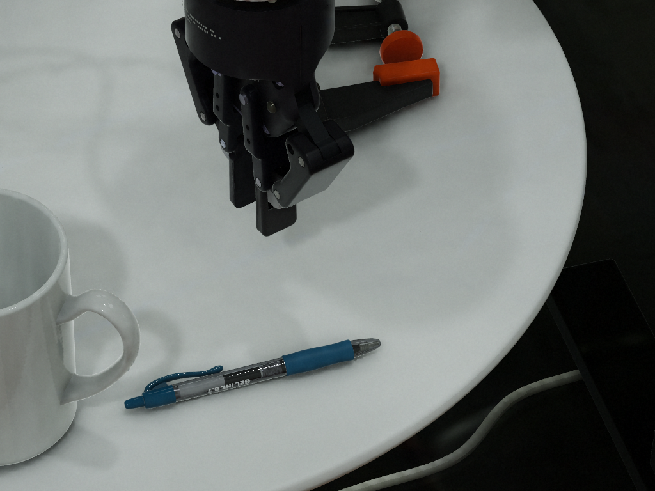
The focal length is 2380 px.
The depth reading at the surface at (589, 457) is 2.2 m.
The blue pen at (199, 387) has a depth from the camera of 1.3 m.
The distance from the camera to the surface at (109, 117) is 1.4 m.
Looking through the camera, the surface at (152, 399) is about 1.3 m away.
